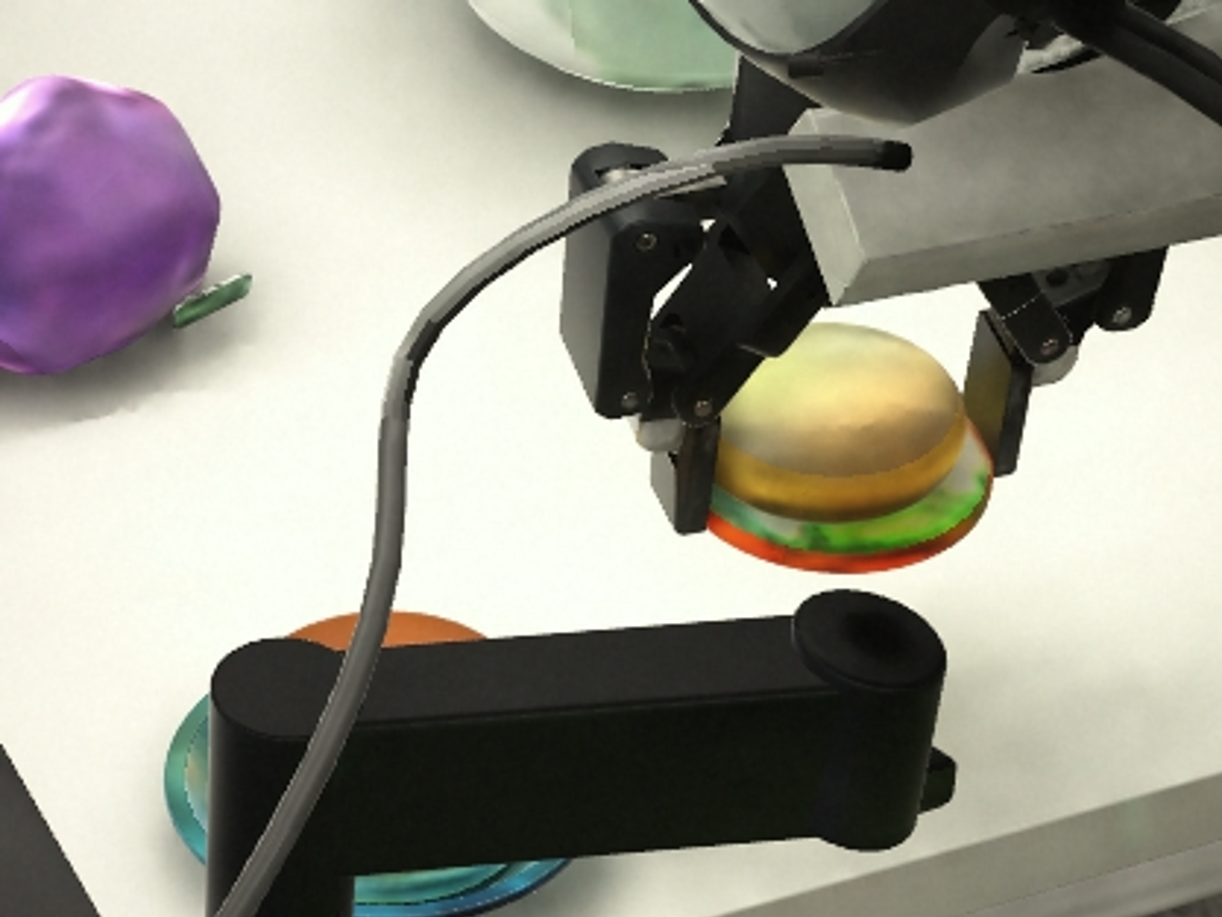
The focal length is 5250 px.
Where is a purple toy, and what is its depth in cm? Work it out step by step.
Location: (124, 235)
Opposite edges: (126, 87), (126, 348)
Apparent size = 348 - 87 = 261 px
Real size ~ 6.5 cm
Distance from the camera = focal length * real size / apparent size = 5250 * 6.5 / 261 = 130.7 cm
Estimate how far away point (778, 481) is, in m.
1.196
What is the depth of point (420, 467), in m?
1.307
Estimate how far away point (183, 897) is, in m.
1.183
